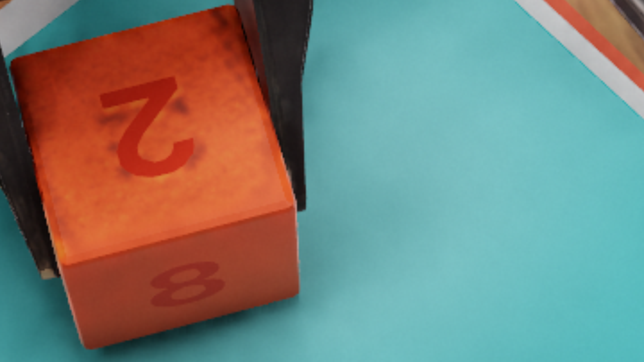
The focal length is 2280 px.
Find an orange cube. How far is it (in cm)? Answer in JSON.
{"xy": [181, 112], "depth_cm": 57.9}
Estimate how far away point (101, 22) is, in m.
0.665
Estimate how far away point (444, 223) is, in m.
0.630
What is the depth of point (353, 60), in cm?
65.4
